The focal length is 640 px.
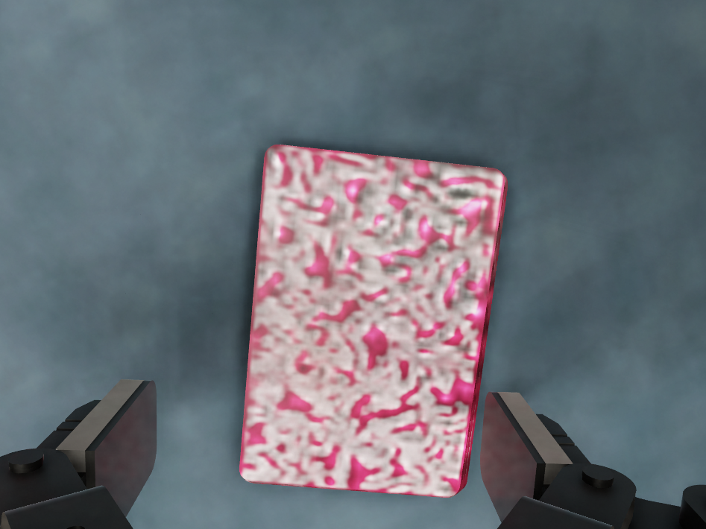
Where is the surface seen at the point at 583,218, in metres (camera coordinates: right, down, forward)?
(0.059, -0.012, 0.162)

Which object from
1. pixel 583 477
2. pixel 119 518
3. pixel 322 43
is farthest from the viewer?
pixel 322 43

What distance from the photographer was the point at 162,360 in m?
0.166

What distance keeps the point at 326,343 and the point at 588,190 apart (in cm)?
7.7

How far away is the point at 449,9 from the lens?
0.500 feet

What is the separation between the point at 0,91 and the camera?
0.503 ft

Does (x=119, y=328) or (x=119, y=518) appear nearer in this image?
(x=119, y=518)

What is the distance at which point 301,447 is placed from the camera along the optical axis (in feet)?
0.546

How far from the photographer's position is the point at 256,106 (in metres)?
0.155

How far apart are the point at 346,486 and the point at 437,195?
0.080 metres

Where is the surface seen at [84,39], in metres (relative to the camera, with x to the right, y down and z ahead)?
(-0.063, -0.053, 0.152)

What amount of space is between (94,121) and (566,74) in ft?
0.379

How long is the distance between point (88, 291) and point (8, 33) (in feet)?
0.210

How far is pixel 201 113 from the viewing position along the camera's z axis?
0.510ft

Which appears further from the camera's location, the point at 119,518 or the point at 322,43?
the point at 322,43

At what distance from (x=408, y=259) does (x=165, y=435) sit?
80mm

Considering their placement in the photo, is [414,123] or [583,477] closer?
[583,477]

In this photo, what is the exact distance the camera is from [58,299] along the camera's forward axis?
0.534 feet

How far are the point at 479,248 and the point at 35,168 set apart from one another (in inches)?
4.36

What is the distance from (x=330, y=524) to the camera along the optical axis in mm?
176

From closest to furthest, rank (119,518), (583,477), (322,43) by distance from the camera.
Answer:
(119,518) → (583,477) → (322,43)

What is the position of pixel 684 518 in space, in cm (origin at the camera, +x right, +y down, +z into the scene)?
(5.2, 4.0, 9.9)

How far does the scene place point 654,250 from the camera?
16.4 centimetres
